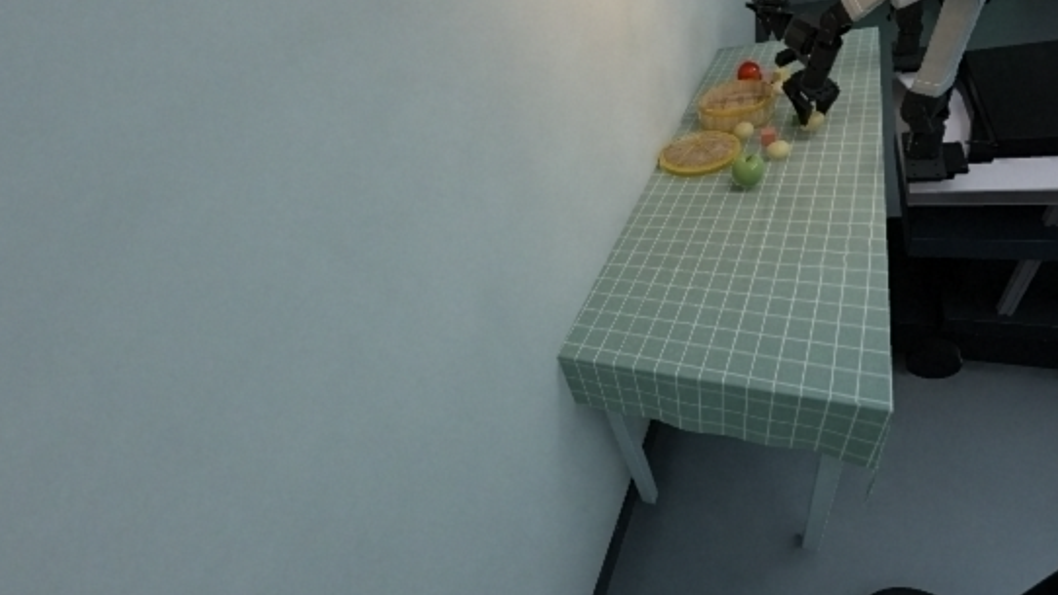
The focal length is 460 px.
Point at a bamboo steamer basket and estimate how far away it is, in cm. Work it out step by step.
Position in the image: (721, 98)
Edge pixels: (696, 107), (774, 107)
Apparent span = 774 - 696 = 78 px
Actual span ≈ 23.4 cm
Distance from the camera = focal length · actual span / apparent span = 460 · 23.4 / 78 = 138.0 cm
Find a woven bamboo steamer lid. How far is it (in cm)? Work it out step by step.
Position in the image: (725, 149)
Edge pixels: (660, 160), (739, 147)
Apparent span = √((739 - 660)² + (160 - 147)²) = 80 px
Actual span ≈ 21.2 cm
Distance from the camera = focal length · actual span / apparent span = 460 · 21.2 / 80 = 121.9 cm
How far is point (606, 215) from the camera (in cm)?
102.2
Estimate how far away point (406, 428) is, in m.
0.56
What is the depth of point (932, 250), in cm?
114.3
